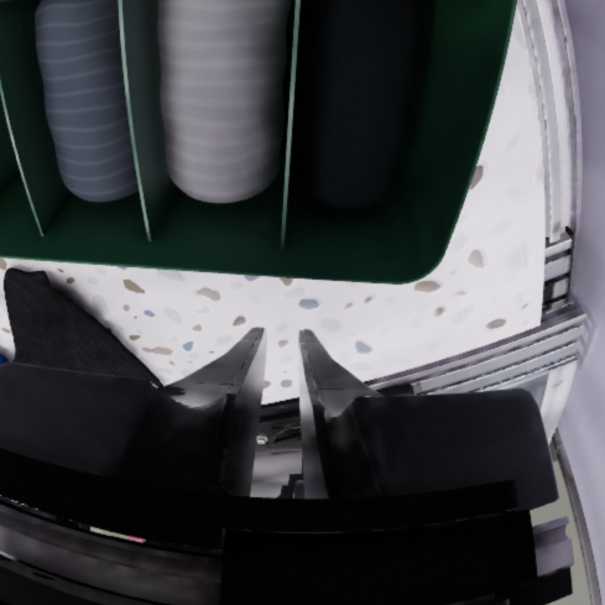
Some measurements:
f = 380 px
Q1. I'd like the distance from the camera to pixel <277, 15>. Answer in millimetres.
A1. That's 116 mm.

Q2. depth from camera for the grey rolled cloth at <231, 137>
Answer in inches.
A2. Approximately 5.4 in.

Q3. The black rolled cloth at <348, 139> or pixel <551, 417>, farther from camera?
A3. The farther one is pixel <551, 417>.

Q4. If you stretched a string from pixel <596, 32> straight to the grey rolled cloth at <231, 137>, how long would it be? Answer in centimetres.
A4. 22.6 cm

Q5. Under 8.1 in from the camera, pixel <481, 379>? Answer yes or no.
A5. no

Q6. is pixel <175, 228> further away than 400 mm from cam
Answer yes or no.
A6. no

